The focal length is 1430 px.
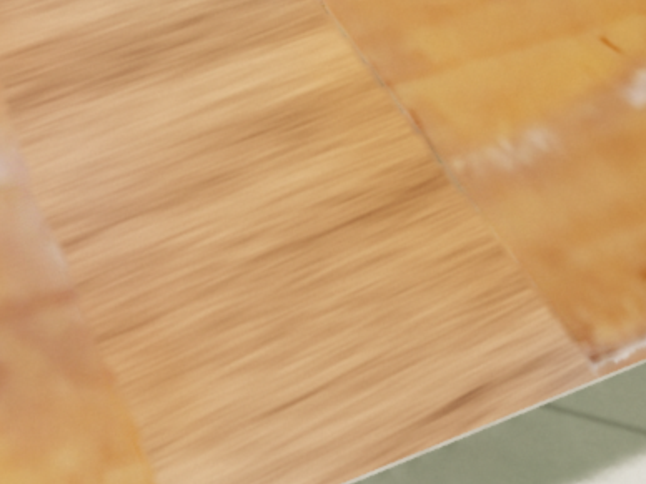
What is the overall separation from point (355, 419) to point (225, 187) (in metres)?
0.094

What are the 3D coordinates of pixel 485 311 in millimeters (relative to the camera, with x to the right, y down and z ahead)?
(59, 26, 528)

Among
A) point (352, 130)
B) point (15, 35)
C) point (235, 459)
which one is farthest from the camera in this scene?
point (352, 130)

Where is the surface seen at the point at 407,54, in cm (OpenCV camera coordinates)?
(3.2, -7.3, 56.1)

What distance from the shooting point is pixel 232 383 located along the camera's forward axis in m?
0.482

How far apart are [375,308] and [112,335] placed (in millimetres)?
97

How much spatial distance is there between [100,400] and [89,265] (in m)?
0.047

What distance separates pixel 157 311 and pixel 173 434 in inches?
1.69

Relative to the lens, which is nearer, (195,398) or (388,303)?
(195,398)

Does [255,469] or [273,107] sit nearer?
[255,469]

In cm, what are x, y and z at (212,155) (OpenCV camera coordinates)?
(-4.0, -3.1, 51.3)

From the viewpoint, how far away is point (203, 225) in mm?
501

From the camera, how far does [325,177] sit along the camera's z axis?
52.6 centimetres

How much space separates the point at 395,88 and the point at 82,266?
14.7cm

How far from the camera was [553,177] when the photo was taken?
56.3cm

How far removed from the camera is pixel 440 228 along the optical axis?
535mm

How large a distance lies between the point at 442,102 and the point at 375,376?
11.8 cm

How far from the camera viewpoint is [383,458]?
19.35 inches

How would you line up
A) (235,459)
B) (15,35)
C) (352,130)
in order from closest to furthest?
(235,459)
(15,35)
(352,130)

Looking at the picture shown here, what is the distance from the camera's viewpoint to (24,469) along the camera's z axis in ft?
1.464

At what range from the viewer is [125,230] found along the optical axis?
490 millimetres

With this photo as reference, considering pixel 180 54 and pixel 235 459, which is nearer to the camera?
pixel 235 459

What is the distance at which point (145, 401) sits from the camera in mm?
469
